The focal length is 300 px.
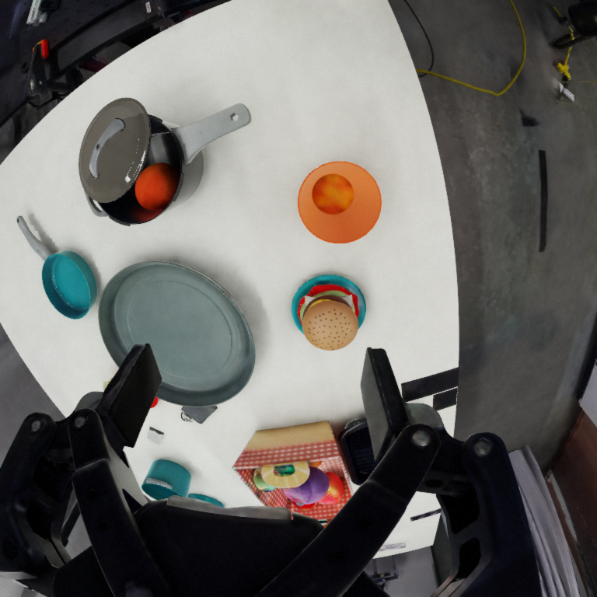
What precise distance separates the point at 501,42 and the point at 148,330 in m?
1.59

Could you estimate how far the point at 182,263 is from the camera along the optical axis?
0.37 metres

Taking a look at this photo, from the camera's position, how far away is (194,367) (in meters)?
0.44

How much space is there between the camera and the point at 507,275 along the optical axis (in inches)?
45.44

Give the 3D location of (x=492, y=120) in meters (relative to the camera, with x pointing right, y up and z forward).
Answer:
(0.788, 0.725, 0.862)

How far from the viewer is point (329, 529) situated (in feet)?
0.15

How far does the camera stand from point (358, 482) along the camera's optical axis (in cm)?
55.2

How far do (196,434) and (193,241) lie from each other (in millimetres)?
399

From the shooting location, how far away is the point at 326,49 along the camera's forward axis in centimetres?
25.1

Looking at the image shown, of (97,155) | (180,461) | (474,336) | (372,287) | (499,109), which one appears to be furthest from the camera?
(474,336)

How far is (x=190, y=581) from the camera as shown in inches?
1.47

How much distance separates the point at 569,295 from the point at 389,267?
1641 millimetres

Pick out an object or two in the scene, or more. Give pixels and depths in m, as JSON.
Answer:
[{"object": "orange cup", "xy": [335, 214], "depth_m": 0.337}, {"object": "teal pot", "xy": [162, 475], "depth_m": 0.537}, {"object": "small teal pan", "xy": [78, 298], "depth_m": 0.397}, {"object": "toy pot lid", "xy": [119, 128], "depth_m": 0.212}, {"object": "toy burger tomato", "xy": [326, 288], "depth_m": 0.359}, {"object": "large gray round pan", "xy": [165, 305], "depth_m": 0.391}]

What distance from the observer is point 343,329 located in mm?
332

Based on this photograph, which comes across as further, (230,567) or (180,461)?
(180,461)

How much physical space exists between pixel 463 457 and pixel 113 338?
1.589 ft

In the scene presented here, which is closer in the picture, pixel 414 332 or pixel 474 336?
pixel 414 332

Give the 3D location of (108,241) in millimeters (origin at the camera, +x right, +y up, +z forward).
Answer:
(-273, 82, 358)
